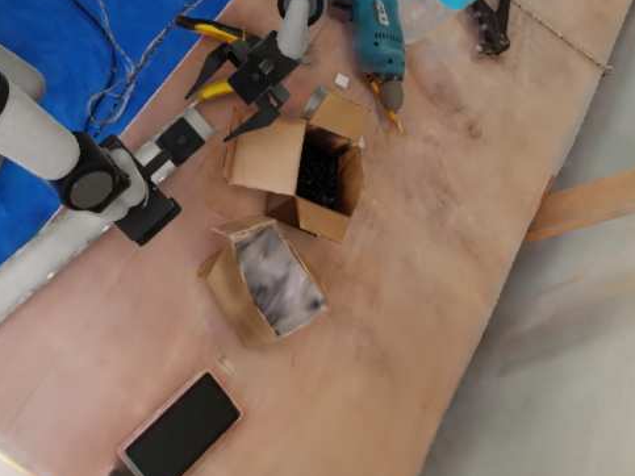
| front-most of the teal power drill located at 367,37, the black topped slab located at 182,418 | the black topped slab |
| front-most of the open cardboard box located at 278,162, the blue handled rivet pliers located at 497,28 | the open cardboard box |
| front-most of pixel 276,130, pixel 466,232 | pixel 276,130 |
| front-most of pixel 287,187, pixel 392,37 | pixel 287,187 |
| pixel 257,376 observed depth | 4.7 feet |
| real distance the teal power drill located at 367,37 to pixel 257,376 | 1.9 feet |
